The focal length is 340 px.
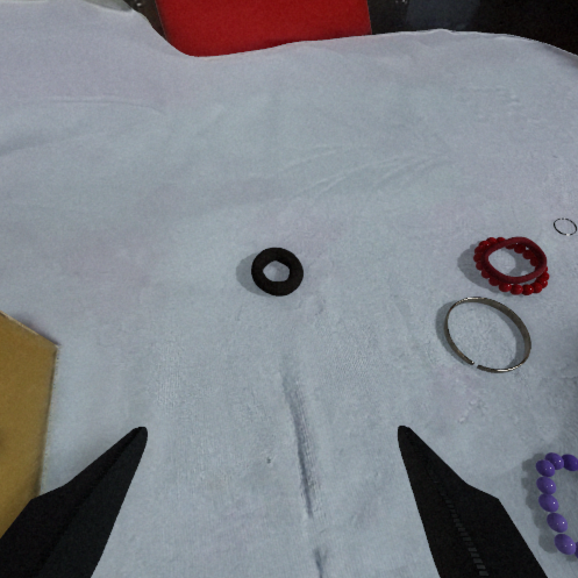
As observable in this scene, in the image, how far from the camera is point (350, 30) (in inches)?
26.93

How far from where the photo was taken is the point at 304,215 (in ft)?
1.125

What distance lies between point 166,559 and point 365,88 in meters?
0.559

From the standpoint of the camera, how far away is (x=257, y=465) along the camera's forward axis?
8.87 inches

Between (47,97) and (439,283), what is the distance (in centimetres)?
52.6

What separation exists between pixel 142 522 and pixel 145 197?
0.298 m

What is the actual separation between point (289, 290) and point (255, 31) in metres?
0.592

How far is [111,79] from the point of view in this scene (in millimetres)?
459

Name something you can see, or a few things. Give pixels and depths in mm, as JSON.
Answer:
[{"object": "dark red hair tie", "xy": [526, 277], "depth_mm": 283}, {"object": "purple bead bracelet", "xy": [551, 504], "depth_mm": 201}]

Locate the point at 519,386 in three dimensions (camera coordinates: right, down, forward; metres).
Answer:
(0.169, 0.072, 0.250)

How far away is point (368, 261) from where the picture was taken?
31.6 centimetres

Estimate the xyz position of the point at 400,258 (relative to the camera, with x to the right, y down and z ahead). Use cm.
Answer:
(10.4, -2.8, 31.8)

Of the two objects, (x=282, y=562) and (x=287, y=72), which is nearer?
(x=282, y=562)

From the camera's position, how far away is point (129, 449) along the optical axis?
10.5 centimetres

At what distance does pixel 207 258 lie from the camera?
0.323 m

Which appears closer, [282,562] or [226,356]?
[282,562]

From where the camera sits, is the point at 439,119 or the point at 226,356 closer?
the point at 226,356

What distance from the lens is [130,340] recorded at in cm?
27.6
